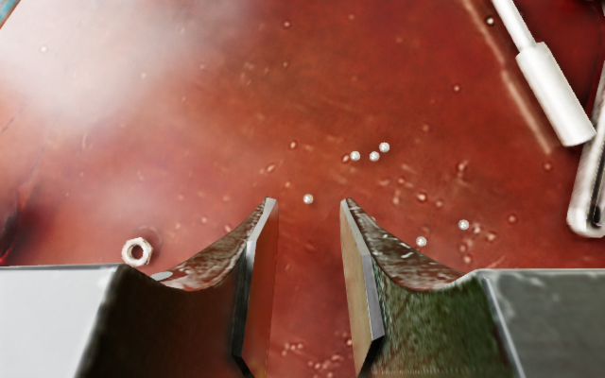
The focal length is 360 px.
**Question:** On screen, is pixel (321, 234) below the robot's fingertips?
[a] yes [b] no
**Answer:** [a]

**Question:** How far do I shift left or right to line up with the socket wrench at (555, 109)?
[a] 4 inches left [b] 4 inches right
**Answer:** [b]

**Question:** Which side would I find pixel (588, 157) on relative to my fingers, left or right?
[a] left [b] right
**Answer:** [b]

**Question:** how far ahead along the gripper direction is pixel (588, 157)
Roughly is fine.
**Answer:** 1 inch.

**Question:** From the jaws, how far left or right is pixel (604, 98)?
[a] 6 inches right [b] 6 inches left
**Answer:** [a]

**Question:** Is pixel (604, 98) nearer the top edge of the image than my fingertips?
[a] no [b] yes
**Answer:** [b]

